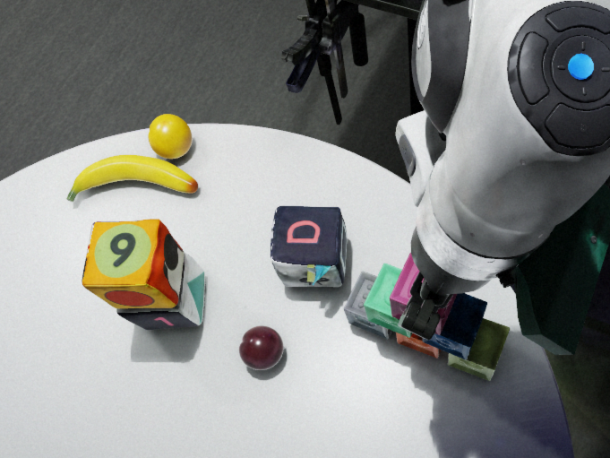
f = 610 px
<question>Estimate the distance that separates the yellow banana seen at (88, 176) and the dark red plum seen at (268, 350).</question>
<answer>0.379 m.</answer>
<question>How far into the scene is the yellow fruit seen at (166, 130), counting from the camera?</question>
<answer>0.840 m.</answer>
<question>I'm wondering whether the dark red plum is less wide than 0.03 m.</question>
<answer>Nope.</answer>
